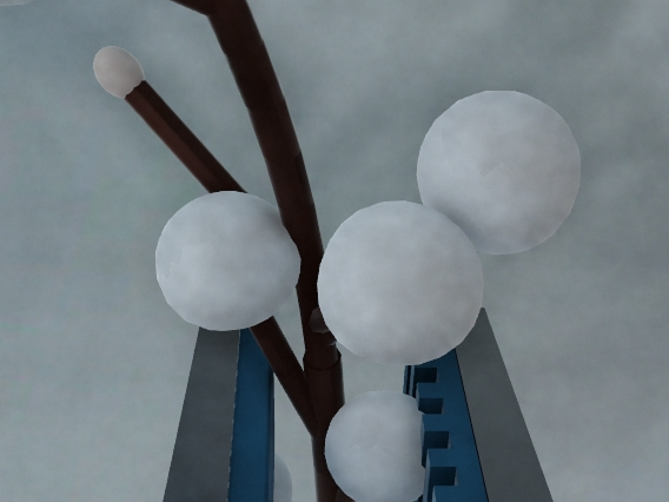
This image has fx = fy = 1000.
what depth is the point at (193, 387) at
Report lengths in cm. Leave out the unit. Answer: 8.4
I'm wondering how far the point at (448, 356) is from the point at (536, 213). Report lengths in cm. Leave out the unit. Answer: 2.9
which is deeper the point at (536, 213) or the point at (209, 378) Answer: point at (209, 378)
The point at (448, 356) and the point at (535, 197): which of them is farther from the lens? Answer: point at (448, 356)
Distance of the point at (363, 490) from camera < 5 cm? Write 1 for yes and 0 for no. Answer: 0
What's the z-distance of the point at (219, 329) from the camera (cm)? Leave out the unit. Answer: 7.6
So how far is the point at (193, 387) from the point at (535, 197) (cm)? Leave out the unit. Answer: 3.6
